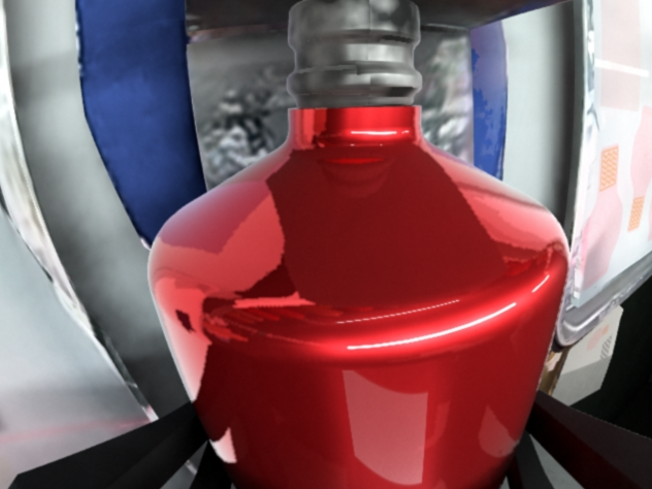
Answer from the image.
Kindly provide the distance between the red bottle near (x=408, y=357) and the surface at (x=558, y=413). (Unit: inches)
It's about 2 inches.
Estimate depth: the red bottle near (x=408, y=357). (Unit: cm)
4 centimetres from the camera.
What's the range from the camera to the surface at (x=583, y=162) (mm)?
About 154 millimetres.
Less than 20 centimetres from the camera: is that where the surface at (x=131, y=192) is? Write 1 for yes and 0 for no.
1
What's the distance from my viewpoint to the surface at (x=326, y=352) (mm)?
Roughly 38 millimetres from the viewpoint.
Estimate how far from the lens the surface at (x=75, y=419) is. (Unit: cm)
That's 10 centimetres.
